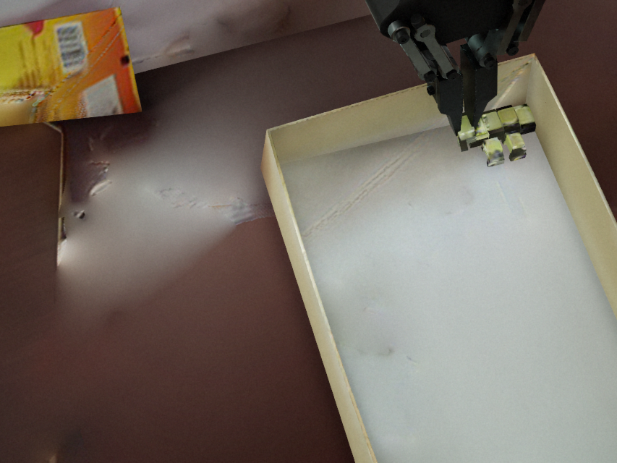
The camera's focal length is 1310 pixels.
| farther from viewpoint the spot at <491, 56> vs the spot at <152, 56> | The spot at <152, 56>. |
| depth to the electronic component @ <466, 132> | 73.9 centimeters. |
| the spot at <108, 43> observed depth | 76.0 centimeters. |
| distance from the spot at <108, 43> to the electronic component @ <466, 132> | 21.2 centimeters. |
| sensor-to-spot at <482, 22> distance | 66.4 centimeters. |
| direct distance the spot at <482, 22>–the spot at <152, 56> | 24.0 centimeters. |
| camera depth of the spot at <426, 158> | 77.6 centimeters. |
